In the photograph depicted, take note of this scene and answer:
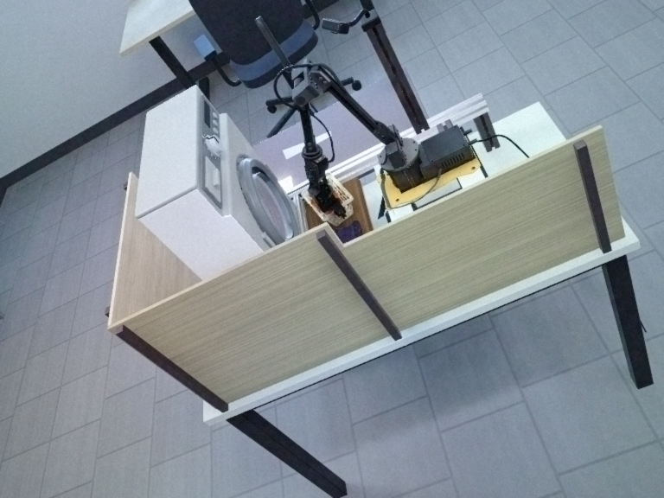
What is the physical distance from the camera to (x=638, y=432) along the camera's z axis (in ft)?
5.96

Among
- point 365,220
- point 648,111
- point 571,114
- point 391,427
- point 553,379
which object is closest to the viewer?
point 365,220

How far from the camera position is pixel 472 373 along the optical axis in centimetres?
217.6

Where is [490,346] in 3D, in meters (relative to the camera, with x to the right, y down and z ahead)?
(0.565, 0.347, 2.207)

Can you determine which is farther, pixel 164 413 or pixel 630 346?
pixel 164 413

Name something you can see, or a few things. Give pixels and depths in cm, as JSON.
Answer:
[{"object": "washing machine soap drawer", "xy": [214, 186], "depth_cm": 122.6}, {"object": "washing machine door", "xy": [282, 223], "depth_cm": 150.3}]

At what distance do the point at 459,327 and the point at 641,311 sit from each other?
2.011ft

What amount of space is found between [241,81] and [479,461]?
227.4 centimetres

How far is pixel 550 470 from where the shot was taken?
6.116 feet

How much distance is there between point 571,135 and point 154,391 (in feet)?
7.12

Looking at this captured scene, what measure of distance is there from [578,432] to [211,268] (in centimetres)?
127.5

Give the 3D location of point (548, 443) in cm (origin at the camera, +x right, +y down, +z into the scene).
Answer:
(66.9, 60.2, 191.3)

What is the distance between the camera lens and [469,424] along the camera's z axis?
206.7 centimetres

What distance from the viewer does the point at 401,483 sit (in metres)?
2.05

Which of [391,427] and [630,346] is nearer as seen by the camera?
[630,346]

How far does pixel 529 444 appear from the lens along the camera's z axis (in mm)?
1938

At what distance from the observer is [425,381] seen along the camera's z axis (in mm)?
2239

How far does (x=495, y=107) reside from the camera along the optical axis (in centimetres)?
296.0
